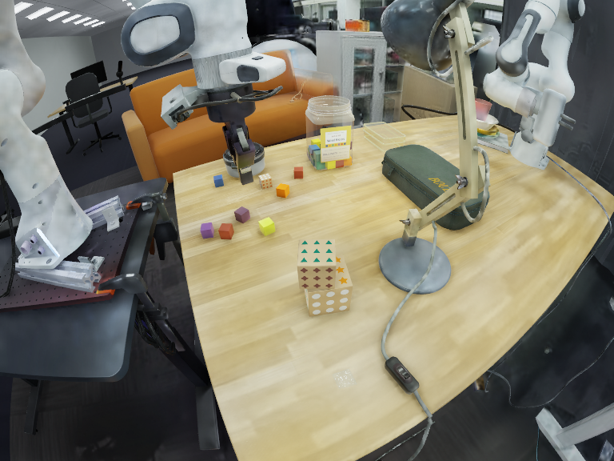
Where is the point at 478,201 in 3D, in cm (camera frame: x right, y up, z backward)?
(39.3, 6.7, -57.8)

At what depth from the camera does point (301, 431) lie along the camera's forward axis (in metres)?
0.322

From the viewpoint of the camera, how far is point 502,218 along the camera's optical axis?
0.639 m

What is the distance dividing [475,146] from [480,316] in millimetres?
303

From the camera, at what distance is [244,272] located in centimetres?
54.5

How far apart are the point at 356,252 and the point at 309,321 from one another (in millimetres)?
183

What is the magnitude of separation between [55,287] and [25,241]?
0.118 metres

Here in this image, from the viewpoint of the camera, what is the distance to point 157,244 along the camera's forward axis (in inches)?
28.06

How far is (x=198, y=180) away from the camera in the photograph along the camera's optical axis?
824mm

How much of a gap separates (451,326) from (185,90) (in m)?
0.566

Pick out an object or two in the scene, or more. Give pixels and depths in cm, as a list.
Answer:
- desk lamp [424, 30]: 34.4 cm
- clear jar [321, 130]: 74.1 cm
- stacked puzzle cube [321, 268]: 39.2 cm
- black inline switch [407, 379]: 35.2 cm

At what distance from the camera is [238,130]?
1.304 feet

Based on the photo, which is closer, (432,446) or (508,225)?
(508,225)

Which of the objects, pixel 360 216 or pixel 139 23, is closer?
pixel 139 23

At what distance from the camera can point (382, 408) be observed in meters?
0.340

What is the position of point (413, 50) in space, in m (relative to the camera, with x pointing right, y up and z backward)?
(0.172, 0.290, -0.380)

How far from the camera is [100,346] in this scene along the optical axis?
363 millimetres

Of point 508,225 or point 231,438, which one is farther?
point 508,225
